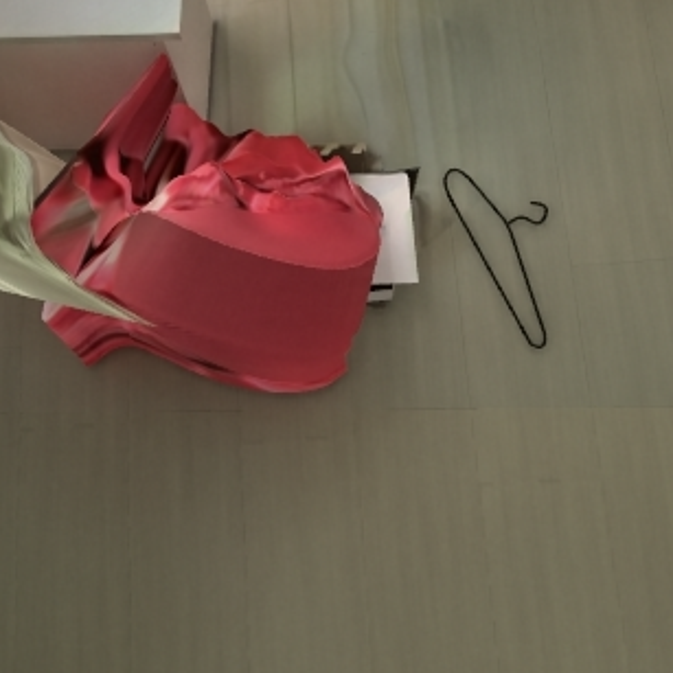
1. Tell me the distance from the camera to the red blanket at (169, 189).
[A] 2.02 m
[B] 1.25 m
A
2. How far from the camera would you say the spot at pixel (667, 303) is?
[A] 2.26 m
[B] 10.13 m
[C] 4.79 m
A
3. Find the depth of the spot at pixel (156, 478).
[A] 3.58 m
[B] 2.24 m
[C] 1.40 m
B
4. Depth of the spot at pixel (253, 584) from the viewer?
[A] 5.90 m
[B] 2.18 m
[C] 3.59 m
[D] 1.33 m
B
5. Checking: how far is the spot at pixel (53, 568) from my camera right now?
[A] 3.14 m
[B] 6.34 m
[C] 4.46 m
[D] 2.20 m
D
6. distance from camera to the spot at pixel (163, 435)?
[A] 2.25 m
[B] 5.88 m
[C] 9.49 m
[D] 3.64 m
A
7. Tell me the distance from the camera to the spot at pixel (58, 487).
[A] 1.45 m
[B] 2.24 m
B
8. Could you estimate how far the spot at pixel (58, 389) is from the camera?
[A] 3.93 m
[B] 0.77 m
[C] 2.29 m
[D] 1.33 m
C
